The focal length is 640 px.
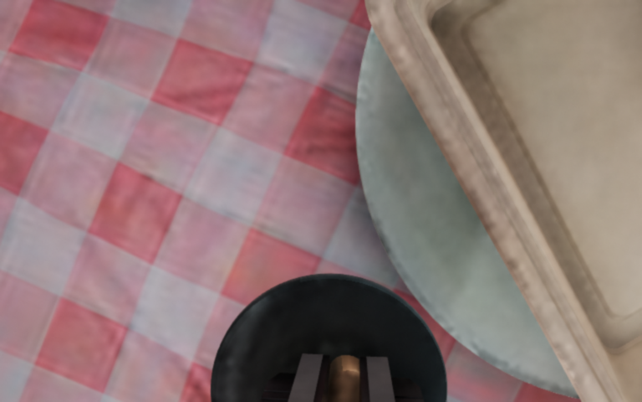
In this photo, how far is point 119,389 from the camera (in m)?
0.266

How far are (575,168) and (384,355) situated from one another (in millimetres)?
115

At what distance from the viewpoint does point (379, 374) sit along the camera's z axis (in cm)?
14.0

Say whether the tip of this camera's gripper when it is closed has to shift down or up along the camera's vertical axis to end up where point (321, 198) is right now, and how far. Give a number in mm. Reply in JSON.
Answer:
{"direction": "up", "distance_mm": 49}

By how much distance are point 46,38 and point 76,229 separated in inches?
3.02

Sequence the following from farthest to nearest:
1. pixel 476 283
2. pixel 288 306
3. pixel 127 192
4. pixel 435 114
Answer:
pixel 127 192
pixel 476 283
pixel 435 114
pixel 288 306

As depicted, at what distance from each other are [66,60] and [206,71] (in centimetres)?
5.7

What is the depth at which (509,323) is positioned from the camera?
23.6 centimetres

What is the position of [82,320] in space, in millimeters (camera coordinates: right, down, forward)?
(-99, 49, 264)

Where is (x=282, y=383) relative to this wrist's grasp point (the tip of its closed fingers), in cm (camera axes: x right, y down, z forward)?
(-1.4, -0.7, -0.5)

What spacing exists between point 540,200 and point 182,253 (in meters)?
0.140

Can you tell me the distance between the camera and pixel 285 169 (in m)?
0.253

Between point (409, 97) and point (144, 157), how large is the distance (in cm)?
10.8

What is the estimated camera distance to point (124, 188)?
0.843 feet

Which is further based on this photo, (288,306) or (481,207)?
(481,207)

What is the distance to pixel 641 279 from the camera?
230mm

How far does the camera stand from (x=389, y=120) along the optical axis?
0.229 m

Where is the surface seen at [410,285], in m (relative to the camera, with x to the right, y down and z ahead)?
(0.033, 0.031, 0.231)

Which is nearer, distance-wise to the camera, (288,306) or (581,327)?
(288,306)

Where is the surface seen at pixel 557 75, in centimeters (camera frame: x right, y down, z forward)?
(8.4, -4.4, 22.5)

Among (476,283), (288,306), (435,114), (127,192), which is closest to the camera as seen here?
(288,306)

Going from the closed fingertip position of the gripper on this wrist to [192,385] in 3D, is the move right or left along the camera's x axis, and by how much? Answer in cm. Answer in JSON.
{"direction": "left", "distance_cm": 5.9}

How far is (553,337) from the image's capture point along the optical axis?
18.9cm

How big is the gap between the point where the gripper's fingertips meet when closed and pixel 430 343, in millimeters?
27

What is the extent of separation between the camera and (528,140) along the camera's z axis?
22.7 cm

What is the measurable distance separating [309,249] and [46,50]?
5.17 inches
